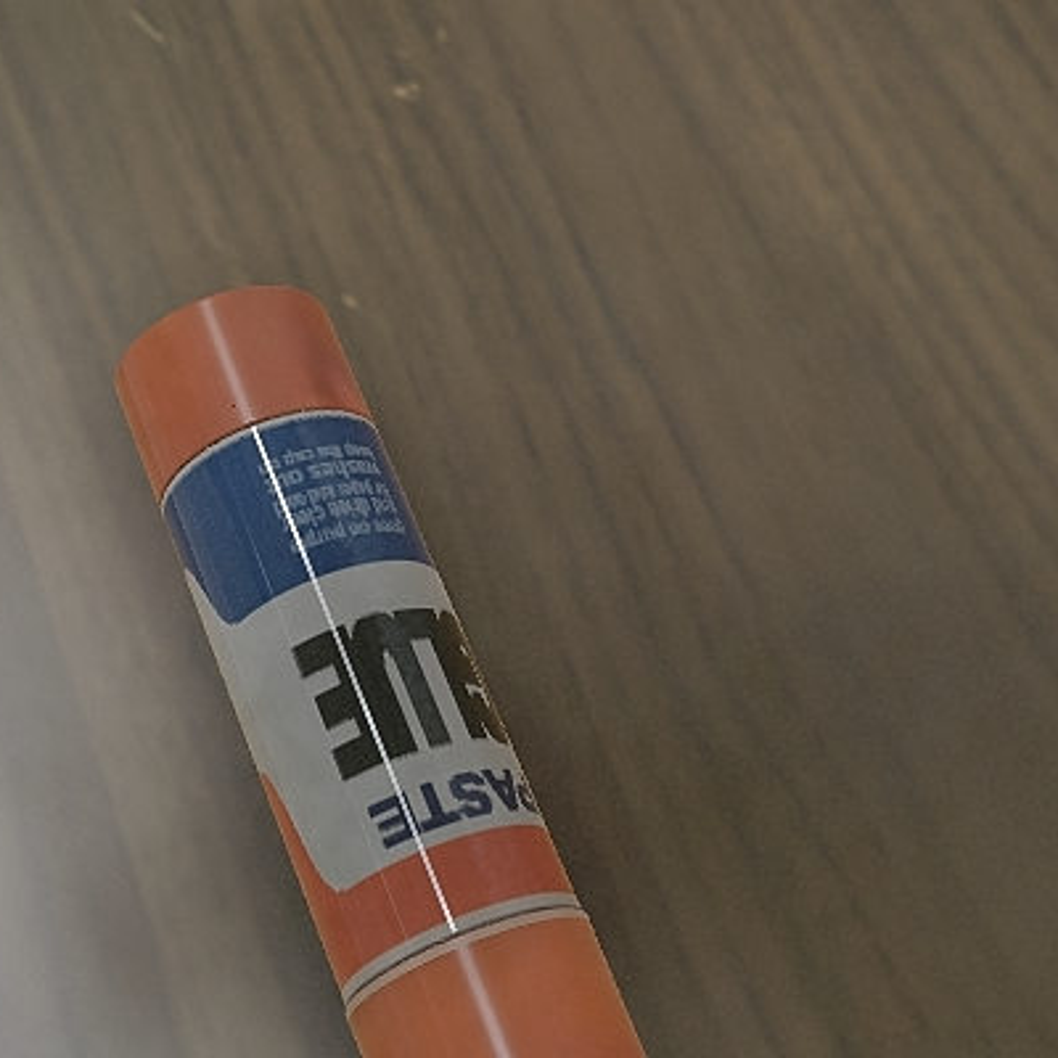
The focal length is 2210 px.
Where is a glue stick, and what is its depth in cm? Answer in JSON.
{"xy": [398, 675], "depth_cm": 23.1}
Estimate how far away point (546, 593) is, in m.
0.266
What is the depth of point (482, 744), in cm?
23.2
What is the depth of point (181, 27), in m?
0.300
